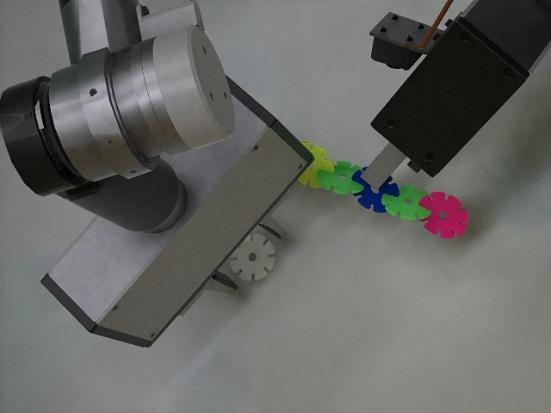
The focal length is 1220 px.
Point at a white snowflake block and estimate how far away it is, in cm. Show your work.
Location: (237, 266)
Endpoints: (239, 275), (270, 241)
Size in the image = √((270 − 239)² + (275 − 241)²) = 46 px
Actual size ≈ 3.2 cm
Distance = focal length × actual size ÷ size in the image = 1220 × 3.2 ÷ 46 = 84.9 cm
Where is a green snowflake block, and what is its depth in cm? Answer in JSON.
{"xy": [413, 196], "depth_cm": 74.9}
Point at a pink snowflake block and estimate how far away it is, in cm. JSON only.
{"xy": [427, 203], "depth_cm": 73.8}
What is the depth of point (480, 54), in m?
0.576
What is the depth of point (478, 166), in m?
0.801
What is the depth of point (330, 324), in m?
0.806
